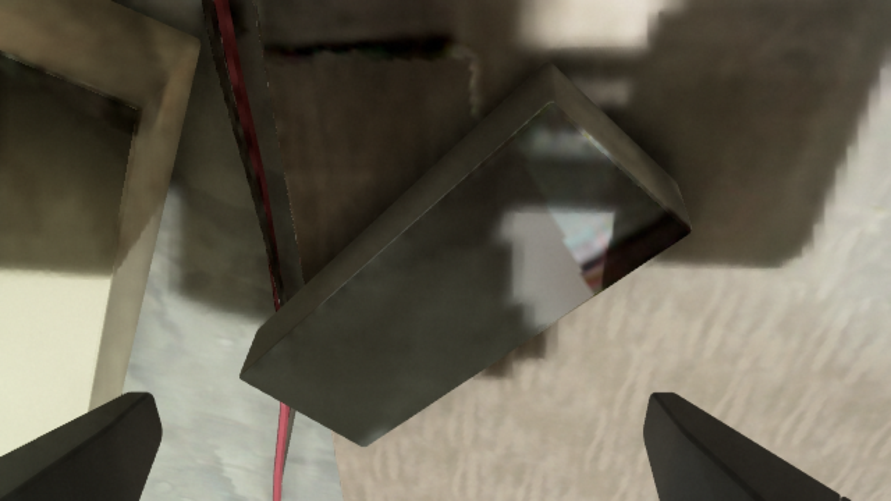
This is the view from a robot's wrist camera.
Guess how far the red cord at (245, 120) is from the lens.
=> 17.0 centimetres
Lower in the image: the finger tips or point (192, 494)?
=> Point (192, 494)
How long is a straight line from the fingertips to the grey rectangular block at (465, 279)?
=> 3.8 centimetres
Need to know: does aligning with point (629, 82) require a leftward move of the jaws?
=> Nope
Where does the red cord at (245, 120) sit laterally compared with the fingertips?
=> Left 4.2 centimetres
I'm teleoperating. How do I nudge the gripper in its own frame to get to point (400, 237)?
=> Left 0.2 centimetres; up 1.4 centimetres; forward 3.6 centimetres
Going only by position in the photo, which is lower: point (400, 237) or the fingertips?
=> The fingertips
